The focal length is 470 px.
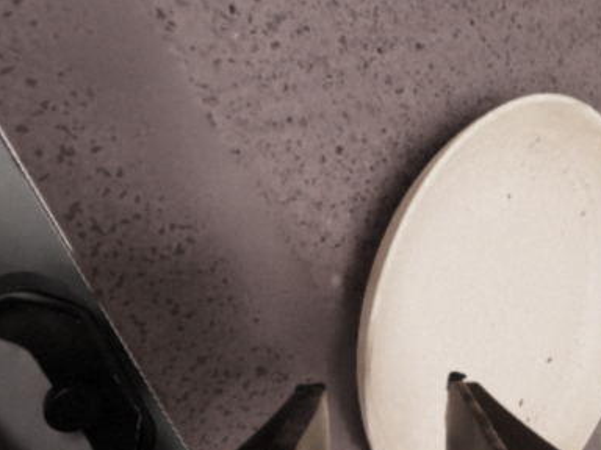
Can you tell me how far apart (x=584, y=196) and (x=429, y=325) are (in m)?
0.120

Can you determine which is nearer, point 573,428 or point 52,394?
point 573,428

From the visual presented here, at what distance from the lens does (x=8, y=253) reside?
84.3 cm

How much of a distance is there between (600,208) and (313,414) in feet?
0.716

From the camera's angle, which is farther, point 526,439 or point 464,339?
point 464,339

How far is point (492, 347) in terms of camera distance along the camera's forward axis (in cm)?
22.0

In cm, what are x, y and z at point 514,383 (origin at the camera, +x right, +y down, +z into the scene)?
(11.4, 8.5, 23.3)

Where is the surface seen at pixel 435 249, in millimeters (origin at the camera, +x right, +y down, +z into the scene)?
(58, 10, 193)

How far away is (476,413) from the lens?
3.33 inches

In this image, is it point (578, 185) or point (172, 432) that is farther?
point (172, 432)

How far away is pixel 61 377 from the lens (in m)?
0.723

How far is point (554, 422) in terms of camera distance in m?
0.241

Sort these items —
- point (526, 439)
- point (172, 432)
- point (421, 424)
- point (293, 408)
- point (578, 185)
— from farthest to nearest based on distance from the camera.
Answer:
point (172, 432) → point (578, 185) → point (421, 424) → point (293, 408) → point (526, 439)

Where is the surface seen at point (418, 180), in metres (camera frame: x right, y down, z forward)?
(0.041, -0.015, 0.158)

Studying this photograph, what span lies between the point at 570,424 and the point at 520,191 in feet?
0.451

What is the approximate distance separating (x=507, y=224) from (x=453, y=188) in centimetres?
4.3

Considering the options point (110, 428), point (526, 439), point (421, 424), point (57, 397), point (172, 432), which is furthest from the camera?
point (172, 432)

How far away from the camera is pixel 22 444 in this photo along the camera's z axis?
0.699 metres

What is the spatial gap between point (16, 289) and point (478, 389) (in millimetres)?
702

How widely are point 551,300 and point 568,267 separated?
0.073 ft

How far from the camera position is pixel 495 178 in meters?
0.205

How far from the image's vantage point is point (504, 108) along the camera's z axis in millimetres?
166

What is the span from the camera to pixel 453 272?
0.200m
